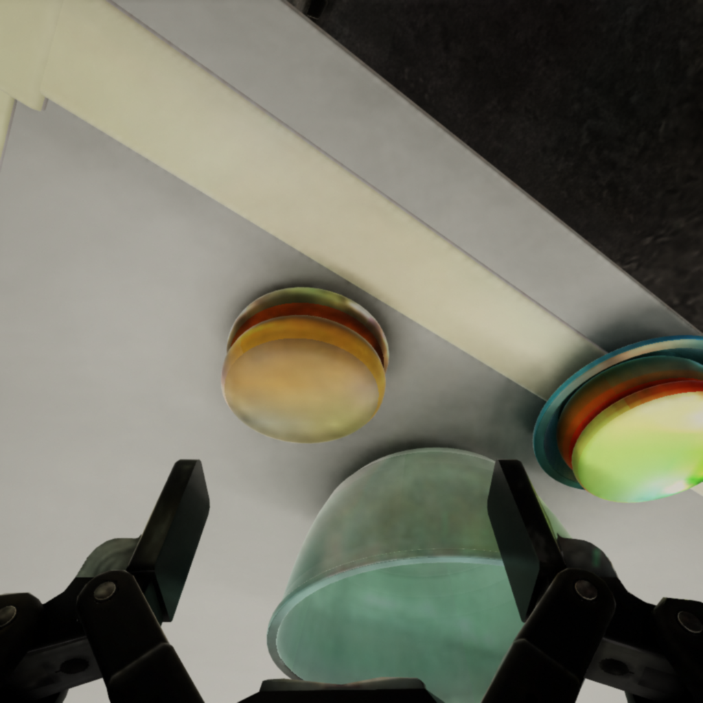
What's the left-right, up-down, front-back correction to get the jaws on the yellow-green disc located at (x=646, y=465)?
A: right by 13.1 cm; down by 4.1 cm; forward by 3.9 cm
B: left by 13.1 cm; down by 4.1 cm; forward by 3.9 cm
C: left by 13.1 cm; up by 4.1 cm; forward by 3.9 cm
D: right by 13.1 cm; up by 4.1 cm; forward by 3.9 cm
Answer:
A
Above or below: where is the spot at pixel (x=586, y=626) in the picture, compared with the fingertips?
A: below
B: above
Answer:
A
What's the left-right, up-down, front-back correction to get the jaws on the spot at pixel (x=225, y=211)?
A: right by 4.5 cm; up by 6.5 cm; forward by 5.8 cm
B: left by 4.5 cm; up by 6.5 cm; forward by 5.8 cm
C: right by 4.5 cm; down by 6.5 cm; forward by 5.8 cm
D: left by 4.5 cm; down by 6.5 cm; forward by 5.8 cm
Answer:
B
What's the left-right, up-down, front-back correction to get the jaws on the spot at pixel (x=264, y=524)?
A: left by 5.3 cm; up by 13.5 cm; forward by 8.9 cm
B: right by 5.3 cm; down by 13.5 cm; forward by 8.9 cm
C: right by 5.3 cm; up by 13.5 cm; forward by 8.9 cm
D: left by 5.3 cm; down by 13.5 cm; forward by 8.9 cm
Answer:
D
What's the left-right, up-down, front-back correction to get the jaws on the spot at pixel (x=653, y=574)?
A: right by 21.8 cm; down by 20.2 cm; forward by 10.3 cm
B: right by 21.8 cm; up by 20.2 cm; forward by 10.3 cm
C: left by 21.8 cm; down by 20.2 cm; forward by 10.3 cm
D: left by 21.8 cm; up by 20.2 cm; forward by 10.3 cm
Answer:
A
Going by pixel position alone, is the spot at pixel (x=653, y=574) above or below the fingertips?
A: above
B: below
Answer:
B
